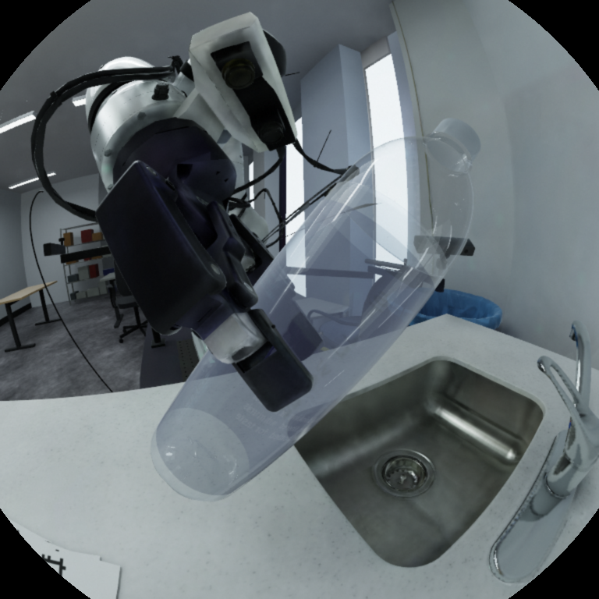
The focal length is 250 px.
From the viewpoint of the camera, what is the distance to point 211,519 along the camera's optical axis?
0.540 feet

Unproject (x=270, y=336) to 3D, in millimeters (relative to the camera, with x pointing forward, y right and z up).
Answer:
(89, -10, -13)

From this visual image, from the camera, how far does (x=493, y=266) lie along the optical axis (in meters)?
1.003

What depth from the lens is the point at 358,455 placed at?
0.401 meters

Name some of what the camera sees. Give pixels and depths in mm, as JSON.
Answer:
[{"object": "clear water bottle", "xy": [371, 213], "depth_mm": 88}, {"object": "chrome tap fixture", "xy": [548, 363], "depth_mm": 144}, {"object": "metal sink drain strainer", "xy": [406, 471], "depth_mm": 374}, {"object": "chrome sink tap", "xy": [580, 331], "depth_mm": 187}]

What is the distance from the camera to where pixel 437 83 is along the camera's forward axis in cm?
95.2

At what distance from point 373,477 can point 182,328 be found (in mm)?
958

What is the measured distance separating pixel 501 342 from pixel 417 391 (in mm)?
272

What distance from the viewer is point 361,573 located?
4.37 inches

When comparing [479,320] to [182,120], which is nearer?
[182,120]

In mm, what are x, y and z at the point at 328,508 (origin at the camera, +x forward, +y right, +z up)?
(183, 28, -202)

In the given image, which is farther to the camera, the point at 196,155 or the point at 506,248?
the point at 506,248

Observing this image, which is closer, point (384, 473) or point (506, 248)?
point (384, 473)

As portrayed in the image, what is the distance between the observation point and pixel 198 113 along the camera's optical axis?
0.122 metres

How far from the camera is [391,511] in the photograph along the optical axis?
0.274m

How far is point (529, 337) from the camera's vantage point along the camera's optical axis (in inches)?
27.97

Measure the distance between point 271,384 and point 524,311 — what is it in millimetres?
1192

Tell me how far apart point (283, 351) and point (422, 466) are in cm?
45.7
